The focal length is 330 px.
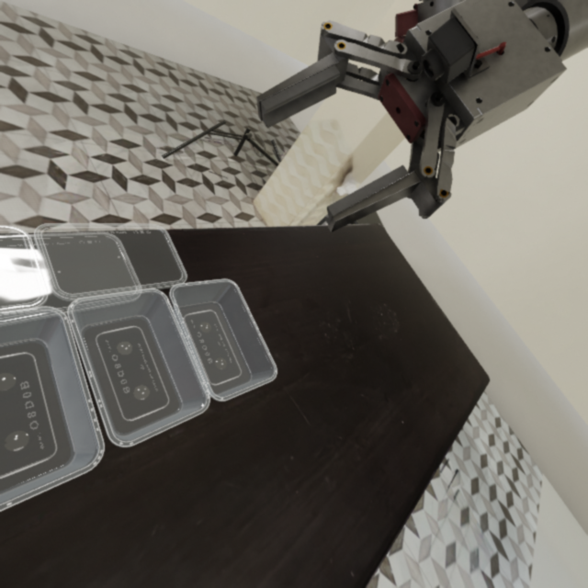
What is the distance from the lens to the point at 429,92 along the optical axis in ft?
0.760

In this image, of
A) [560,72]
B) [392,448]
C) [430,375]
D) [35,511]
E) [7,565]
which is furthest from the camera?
[430,375]

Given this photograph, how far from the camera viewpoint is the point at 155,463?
0.364 metres

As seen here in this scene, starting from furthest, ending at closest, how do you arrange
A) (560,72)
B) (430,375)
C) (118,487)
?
(430,375) > (118,487) > (560,72)

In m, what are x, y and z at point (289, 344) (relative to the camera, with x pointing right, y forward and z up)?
(-0.007, 0.579, -0.088)

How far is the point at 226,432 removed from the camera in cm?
43.0

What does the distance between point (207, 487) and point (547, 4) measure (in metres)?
0.541

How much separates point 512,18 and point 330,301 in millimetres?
533

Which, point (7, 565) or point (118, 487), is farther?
point (118, 487)

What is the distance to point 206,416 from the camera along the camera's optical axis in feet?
1.394

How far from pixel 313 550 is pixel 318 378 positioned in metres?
0.238

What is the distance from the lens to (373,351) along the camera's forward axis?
0.713 meters

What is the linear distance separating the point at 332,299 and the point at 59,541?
561 mm

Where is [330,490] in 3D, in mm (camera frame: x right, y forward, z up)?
(52, 474, -284)

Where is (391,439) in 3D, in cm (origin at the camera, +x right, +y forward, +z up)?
(18.0, 60.3, -26.8)

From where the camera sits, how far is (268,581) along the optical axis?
36.9 cm

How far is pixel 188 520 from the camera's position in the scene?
0.355 m

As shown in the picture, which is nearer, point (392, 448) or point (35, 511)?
point (35, 511)

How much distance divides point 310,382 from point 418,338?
1.385 ft

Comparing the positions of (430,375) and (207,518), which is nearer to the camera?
(207,518)

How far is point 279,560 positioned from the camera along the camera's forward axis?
386mm

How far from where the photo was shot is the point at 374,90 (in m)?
0.257

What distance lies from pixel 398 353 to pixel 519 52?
62.5 centimetres
